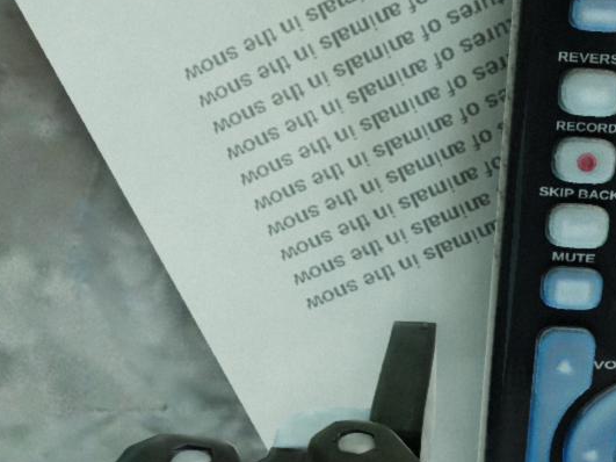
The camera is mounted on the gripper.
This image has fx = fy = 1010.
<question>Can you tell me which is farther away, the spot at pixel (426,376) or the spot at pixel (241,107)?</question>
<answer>The spot at pixel (241,107)</answer>
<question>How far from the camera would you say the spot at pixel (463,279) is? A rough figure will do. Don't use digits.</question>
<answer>Eighteen centimetres</answer>
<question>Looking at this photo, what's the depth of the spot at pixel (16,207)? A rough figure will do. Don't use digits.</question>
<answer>Nineteen centimetres</answer>
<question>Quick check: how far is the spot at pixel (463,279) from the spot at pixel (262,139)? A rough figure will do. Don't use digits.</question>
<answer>Four centimetres</answer>
